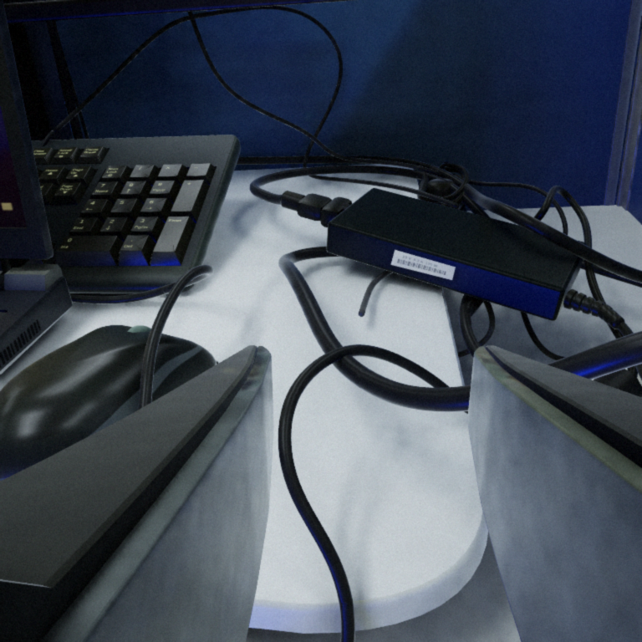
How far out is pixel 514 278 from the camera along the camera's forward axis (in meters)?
0.333

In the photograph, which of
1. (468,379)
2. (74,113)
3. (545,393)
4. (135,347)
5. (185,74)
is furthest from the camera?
(185,74)

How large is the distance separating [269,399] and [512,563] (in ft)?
0.110

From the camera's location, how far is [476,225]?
0.377m

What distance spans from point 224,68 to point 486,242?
33.3 centimetres

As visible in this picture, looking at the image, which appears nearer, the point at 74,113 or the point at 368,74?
the point at 74,113

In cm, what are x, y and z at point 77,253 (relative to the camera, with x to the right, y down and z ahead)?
(-13.8, -3.8, 38.7)

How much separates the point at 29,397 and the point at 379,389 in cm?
12.0

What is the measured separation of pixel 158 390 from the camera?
25.3 cm

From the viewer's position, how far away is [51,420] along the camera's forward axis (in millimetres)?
225

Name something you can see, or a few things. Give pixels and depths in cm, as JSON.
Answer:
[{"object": "thick cable", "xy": [451, 402], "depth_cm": 17.6}, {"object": "power supply", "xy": [391, 229], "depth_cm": 36.7}]

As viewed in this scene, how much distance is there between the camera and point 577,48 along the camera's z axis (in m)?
0.563

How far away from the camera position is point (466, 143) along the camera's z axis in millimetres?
604

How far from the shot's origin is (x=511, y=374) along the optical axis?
78 millimetres

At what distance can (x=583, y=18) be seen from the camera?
55.2 cm

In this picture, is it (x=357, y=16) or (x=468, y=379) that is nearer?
(x=468, y=379)

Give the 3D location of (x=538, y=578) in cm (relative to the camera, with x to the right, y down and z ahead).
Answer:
(2.1, 2.5, 6.6)

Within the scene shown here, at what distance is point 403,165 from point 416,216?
166mm
